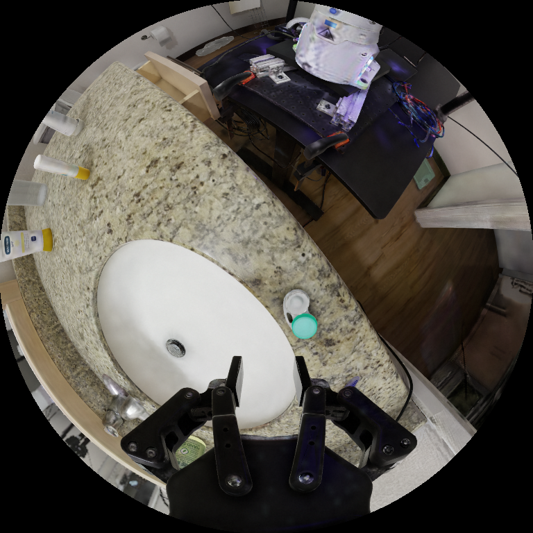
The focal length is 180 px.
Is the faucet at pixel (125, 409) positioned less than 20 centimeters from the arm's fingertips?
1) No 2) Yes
1) No

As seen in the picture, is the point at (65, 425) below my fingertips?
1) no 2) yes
2) yes

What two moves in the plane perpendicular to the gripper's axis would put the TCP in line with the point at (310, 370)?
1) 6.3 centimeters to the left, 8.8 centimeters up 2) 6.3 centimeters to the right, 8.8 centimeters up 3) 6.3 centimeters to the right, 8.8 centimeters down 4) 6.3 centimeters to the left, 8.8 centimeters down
3) 6.3 centimeters to the right, 8.8 centimeters down

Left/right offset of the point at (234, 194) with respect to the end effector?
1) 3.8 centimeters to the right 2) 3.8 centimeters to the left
2) 3.8 centimeters to the left

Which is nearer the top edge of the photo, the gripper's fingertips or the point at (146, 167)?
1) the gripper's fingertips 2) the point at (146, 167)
2) the point at (146, 167)

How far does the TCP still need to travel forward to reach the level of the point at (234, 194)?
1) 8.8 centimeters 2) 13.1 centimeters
1) 8.8 centimeters

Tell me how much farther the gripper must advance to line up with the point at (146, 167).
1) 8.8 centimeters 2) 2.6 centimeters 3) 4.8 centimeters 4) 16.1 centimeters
1) 8.8 centimeters

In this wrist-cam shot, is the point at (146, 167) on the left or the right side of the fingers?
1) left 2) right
1) left

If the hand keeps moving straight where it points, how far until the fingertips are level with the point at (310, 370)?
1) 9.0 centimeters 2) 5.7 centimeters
1) 9.0 centimeters

